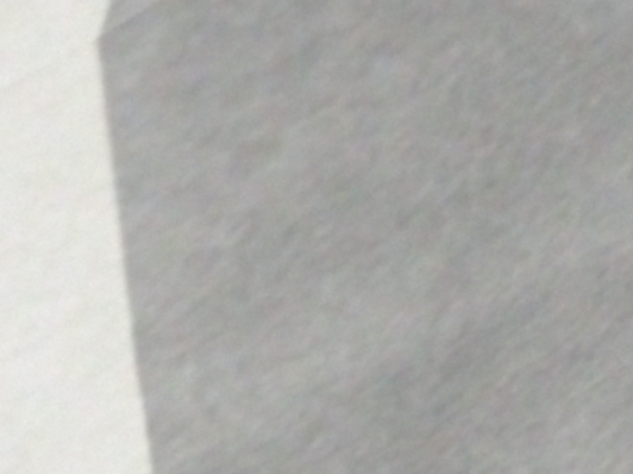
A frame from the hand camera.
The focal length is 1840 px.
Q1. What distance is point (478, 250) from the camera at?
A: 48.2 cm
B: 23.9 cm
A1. B: 23.9 cm

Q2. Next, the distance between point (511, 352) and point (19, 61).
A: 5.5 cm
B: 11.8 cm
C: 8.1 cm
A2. B: 11.8 cm

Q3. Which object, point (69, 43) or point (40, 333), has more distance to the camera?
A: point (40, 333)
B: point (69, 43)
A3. A: point (40, 333)

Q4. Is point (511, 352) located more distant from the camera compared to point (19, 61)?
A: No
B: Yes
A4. B: Yes

